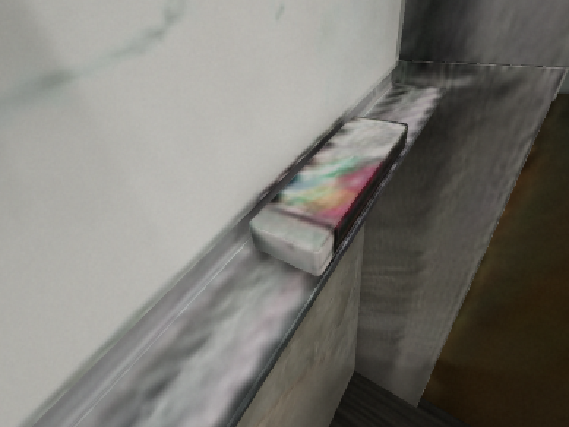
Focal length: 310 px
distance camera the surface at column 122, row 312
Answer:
0.129 meters
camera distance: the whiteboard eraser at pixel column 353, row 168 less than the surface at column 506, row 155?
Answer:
yes
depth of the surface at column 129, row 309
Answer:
0.132 meters
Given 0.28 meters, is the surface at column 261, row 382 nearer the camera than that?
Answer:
yes
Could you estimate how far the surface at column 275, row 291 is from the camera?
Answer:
0.168 meters
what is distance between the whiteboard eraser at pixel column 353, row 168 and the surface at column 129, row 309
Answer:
0.148 meters
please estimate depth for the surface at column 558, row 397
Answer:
0.583 meters
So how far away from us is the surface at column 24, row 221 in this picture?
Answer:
0.088 meters
